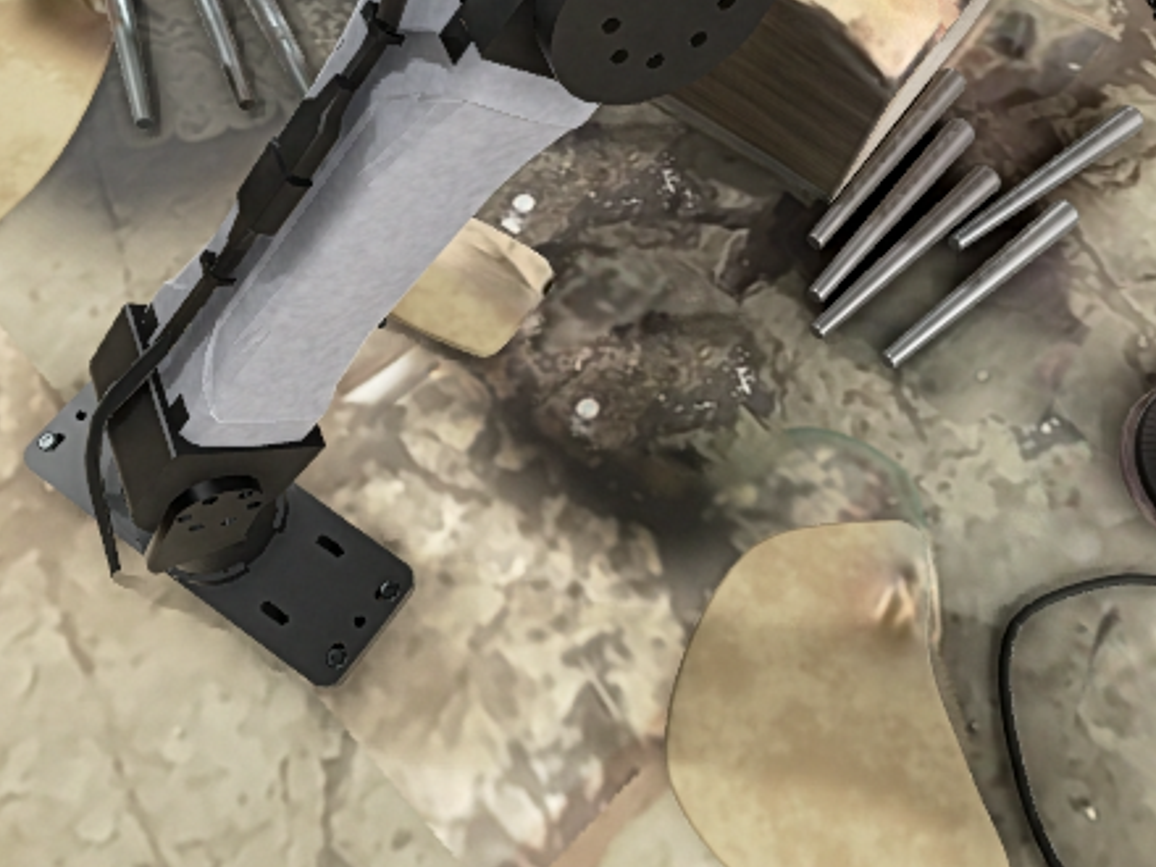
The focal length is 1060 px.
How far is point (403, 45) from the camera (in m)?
0.284
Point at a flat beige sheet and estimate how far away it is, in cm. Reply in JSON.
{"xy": [807, 773], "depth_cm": 50.2}
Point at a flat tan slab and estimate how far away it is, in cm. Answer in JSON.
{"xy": [11, 32], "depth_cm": 65.1}
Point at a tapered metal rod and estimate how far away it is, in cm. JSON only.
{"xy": [1007, 208], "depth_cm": 62.2}
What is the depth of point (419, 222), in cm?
32.6
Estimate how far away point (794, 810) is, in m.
0.496
